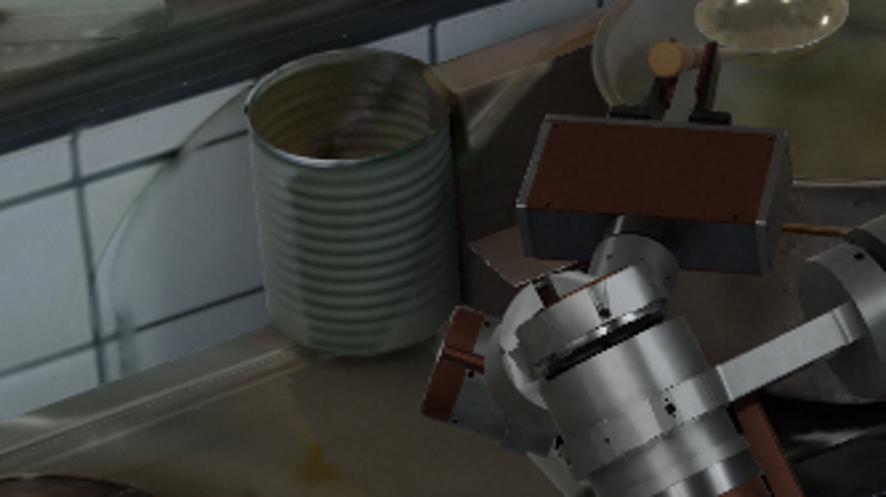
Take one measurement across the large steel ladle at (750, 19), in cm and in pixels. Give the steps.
True size ~ 10.8 cm
Edge pixels: (694, 19), (846, 19)
Size in the image = 846 - 694 = 152 px
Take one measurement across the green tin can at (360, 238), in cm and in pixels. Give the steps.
True size ~ 23.5 cm
Edge pixels: (339, 50), (373, 353)
Size in the image = sqrt((373 - 339)**2 + (353 - 50)**2) = 305 px
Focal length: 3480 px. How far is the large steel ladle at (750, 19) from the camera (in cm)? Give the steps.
Depth = focal length * true size / size in the image = 3480 * 10.8 / 152 = 247.3 cm
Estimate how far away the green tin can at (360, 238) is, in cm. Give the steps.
Depth = focal length * true size / size in the image = 3480 * 23.5 / 305 = 268.1 cm
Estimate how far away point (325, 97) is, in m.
2.705
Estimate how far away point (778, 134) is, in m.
2.101
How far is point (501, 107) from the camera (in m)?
2.634
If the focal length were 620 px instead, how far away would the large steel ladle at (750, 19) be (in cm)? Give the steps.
Depth = focal length * true size / size in the image = 620 * 10.8 / 152 = 44.1 cm
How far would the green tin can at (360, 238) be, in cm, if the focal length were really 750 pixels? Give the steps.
Depth = focal length * true size / size in the image = 750 * 23.5 / 305 = 57.8 cm
